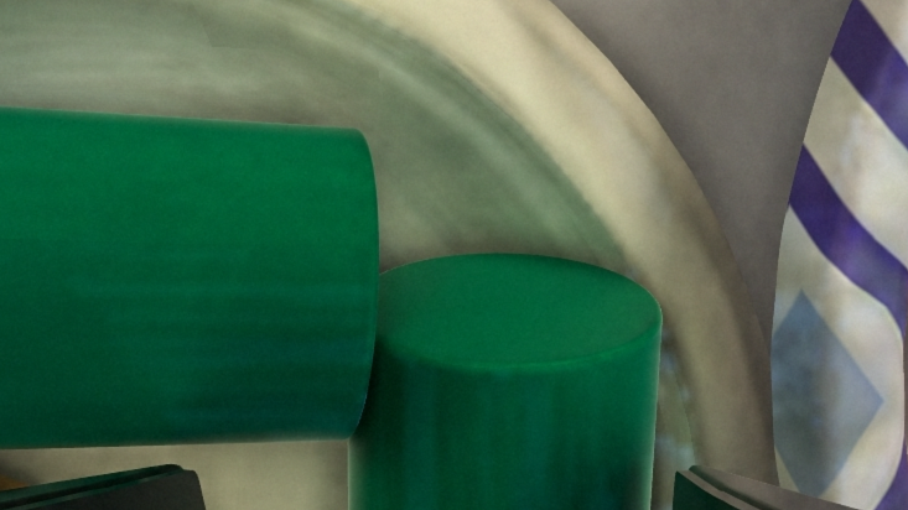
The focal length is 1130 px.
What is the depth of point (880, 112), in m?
0.098
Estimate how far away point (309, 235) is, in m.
0.093
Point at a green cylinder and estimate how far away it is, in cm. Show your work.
Pixel: (159, 306)
Endpoints: (146, 115), (146, 445)
Size in pixels = 445 - 115 = 330 px
True size ≈ 2.8 cm
Depth = focal length × true size / size in pixels = 1130 × 2.8 / 330 = 9.6 cm
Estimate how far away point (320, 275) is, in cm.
9.2
